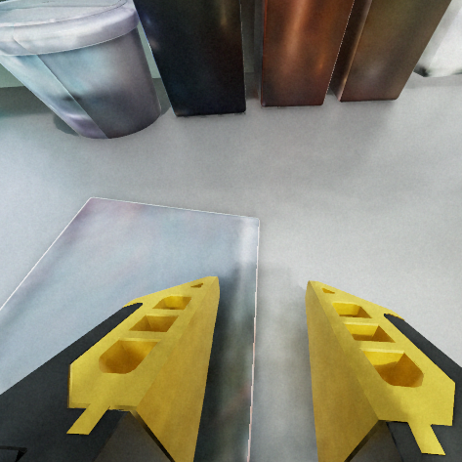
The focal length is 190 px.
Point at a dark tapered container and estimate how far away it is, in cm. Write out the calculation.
Location: (203, 4)
Edge pixels: (141, 26), (241, 20)
Size in pixels = sqrt((241 - 141)^2 + (26 - 20)^2) = 100 px
Physical size: about 8.9 cm
Distance = focal length * physical size / size in pixels = 190 * 8.9 / 100 = 16.9 cm
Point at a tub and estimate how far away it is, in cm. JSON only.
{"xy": [25, 36], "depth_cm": 13.0}
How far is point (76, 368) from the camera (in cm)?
4.0
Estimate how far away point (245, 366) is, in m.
0.10
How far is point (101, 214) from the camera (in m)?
0.15
